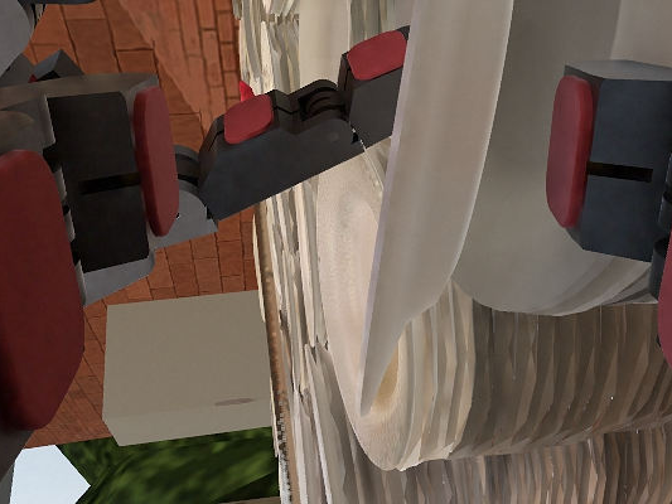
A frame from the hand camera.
The distance from the camera to pixel (298, 266) is 905 mm.
In camera coordinates, pixel (294, 159) has a depth of 305 mm.
The estimated depth of pixel (58, 214) from the camera is 87 mm.
From the lens, pixel (412, 151) is about 124 mm away.
The range from the camera to pixel (667, 371) is 360 mm.
